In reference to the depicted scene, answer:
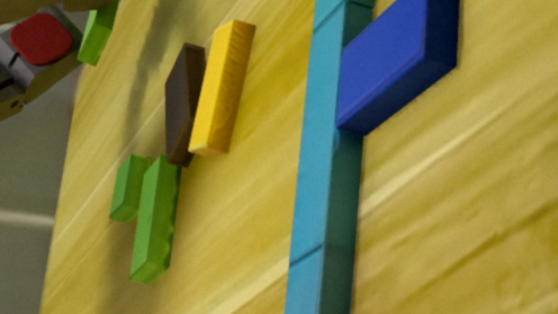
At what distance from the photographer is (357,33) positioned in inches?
16.98

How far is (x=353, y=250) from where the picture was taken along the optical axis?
1.319ft

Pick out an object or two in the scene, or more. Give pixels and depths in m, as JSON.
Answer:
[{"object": "yellow block", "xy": [215, 95], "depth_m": 0.557}, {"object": "dark blue flat block", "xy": [367, 100], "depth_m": 0.394}, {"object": "long light blue block", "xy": [316, 215], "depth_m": 0.410}]

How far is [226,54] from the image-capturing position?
55.8cm

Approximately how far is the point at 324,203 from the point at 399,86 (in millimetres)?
49

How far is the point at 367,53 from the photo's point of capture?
40.3cm

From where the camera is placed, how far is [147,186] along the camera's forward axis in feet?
2.074

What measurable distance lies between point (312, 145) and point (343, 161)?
0.067ft

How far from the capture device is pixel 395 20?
38.8cm

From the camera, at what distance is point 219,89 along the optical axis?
0.555m

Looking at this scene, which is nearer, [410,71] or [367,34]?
[410,71]

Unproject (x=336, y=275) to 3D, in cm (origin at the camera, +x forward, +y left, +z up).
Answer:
(39.7, -1.8, -3.7)

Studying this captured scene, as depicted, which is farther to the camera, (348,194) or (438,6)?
(348,194)

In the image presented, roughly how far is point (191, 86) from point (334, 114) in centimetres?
20.4

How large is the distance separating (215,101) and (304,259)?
0.522 ft

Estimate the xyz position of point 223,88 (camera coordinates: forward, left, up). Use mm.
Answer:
(556, 24, 30)

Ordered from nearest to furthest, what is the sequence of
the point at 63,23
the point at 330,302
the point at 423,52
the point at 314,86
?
the point at 423,52 → the point at 330,302 → the point at 314,86 → the point at 63,23

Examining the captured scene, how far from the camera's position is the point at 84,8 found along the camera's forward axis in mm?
694
